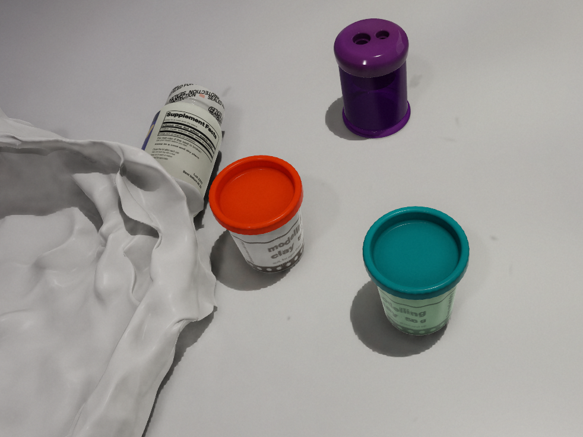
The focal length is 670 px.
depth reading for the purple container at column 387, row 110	42.7 centimetres.
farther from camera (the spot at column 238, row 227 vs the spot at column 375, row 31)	The spot at column 375, row 31.
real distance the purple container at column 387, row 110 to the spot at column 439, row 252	13.4 centimetres.
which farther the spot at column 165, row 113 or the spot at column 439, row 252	The spot at column 165, row 113.
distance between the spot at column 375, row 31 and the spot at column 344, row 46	2.2 centimetres.
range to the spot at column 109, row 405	31.6 centimetres.
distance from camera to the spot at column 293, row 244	37.8 centimetres.
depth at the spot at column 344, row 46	40.4 centimetres.
